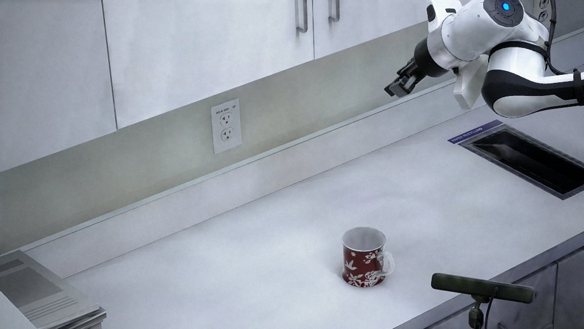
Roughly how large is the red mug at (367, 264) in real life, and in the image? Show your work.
Real span: about 12.8 cm
Endpoints: (367, 226), (368, 287)
Apparent span = sqrt((368 - 367)^2 + (287 - 226)^2) = 61 px
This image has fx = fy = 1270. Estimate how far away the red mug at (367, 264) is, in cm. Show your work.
Depth = focal length * real span / apparent span = 1270 * 12.8 / 61 = 266.5 cm
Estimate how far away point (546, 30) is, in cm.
217.7
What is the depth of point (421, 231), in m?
2.809
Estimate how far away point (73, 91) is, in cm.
216.4
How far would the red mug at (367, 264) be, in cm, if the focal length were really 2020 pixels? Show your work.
Depth = focal length * real span / apparent span = 2020 * 12.8 / 61 = 423.9 cm
